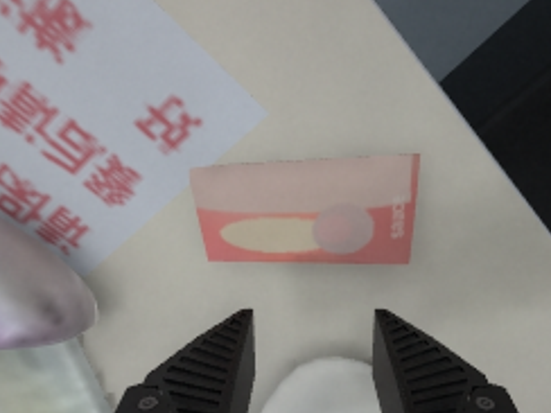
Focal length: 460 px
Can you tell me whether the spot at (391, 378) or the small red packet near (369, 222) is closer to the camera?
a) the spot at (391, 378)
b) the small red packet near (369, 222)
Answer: a)
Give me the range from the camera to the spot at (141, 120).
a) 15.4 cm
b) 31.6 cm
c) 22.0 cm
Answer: a)
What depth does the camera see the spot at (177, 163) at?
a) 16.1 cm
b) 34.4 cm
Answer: a)
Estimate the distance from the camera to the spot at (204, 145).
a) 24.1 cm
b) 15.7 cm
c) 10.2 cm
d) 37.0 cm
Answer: b)
